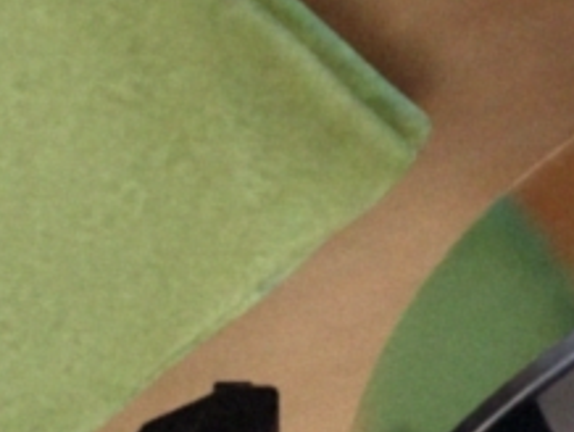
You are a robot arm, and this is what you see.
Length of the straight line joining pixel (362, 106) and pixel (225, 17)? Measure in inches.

0.7 inches.

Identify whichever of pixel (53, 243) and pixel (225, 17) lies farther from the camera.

Pixel (53, 243).

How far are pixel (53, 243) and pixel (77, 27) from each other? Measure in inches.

1.1 inches.

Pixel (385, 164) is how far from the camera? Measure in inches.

5.2 inches.

